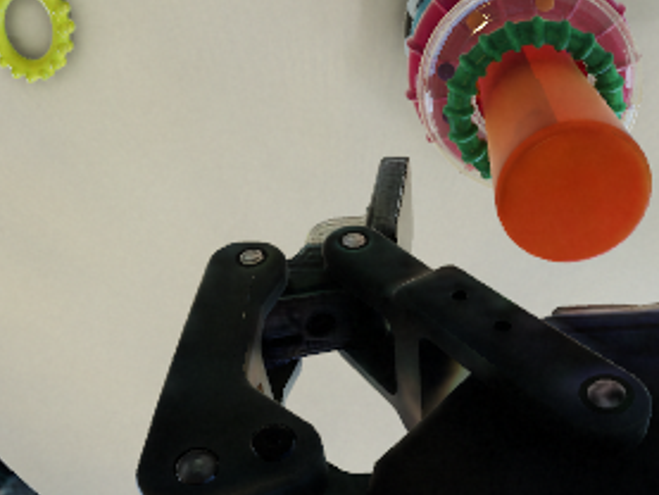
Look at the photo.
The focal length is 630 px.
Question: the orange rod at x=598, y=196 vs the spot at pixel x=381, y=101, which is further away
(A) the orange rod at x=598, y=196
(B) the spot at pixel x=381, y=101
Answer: B

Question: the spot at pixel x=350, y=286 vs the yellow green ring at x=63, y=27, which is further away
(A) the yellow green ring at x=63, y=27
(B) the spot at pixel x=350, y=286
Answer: A

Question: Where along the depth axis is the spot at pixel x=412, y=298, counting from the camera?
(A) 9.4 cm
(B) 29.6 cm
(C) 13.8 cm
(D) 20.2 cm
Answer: A

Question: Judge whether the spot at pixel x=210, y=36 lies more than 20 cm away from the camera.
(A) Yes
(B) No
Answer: A

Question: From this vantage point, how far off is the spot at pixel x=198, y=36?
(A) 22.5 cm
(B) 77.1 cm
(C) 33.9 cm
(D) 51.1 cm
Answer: C

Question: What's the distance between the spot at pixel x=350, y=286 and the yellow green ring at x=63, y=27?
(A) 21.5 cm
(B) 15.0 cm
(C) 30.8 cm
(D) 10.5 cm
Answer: C

